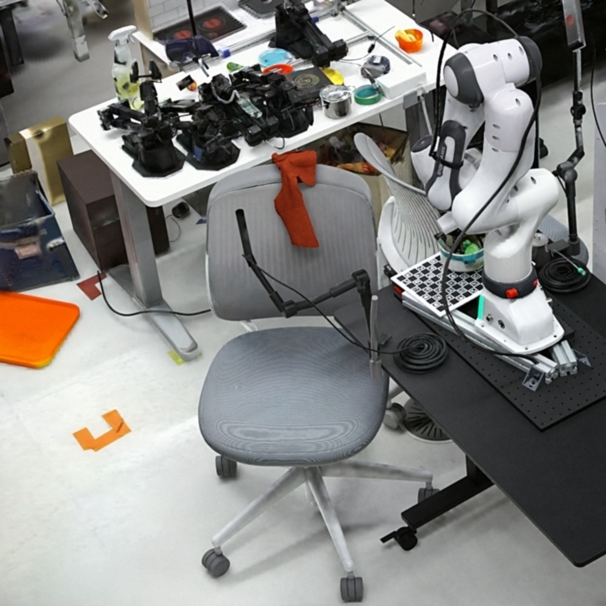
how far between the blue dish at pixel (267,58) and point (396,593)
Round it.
Looks like 6 ft.

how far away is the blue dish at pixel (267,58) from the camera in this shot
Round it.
Roughly 17 ft.

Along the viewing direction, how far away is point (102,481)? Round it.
16 ft.

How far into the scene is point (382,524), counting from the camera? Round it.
Depth: 15 ft.

